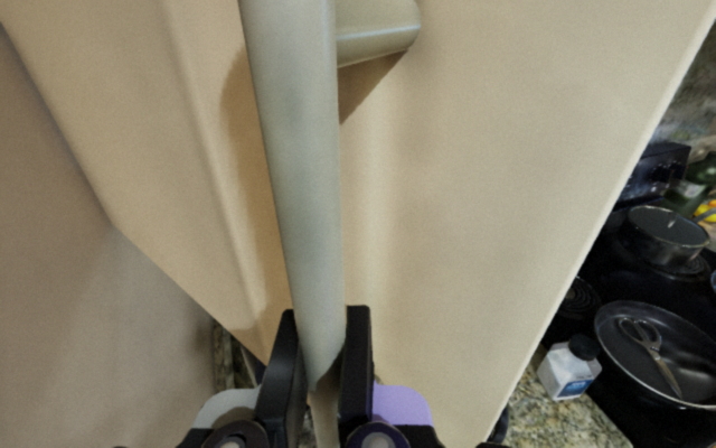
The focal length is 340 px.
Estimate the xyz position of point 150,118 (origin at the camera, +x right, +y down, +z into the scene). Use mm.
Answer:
(-98, -50, 159)

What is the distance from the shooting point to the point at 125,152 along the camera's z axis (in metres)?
0.21

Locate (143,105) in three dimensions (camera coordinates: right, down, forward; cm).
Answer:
(-10.0, -5.5, 15.7)

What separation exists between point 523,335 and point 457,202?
3.6 cm

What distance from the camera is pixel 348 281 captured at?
0.12 metres

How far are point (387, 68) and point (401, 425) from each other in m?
0.07

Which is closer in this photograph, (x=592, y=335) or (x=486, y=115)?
(x=486, y=115)

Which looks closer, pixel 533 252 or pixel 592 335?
pixel 533 252

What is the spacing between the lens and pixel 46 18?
0.19 m

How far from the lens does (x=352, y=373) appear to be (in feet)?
0.25

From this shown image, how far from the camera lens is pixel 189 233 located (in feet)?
0.67

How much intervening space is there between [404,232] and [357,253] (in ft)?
0.07

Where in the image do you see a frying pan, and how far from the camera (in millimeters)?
[677,345], 837 millimeters

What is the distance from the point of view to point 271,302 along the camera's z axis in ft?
0.57

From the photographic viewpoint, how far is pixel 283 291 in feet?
0.51

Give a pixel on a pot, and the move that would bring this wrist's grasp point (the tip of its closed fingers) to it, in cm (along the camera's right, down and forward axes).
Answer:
[651, 245], offset (92.4, 3.4, 94.1)

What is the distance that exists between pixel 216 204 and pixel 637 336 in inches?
42.89

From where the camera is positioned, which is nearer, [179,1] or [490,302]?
[490,302]

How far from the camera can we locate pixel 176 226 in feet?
0.71
